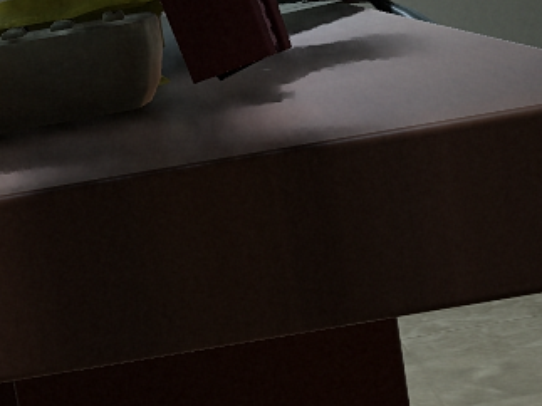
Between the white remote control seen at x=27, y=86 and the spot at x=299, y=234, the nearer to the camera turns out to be the spot at x=299, y=234.
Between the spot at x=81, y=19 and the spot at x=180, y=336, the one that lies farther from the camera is the spot at x=81, y=19.
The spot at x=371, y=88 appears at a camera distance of 0.287 m.
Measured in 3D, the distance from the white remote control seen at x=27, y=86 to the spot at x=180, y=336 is 0.106 m.
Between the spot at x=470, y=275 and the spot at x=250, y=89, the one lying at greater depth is the spot at x=250, y=89.
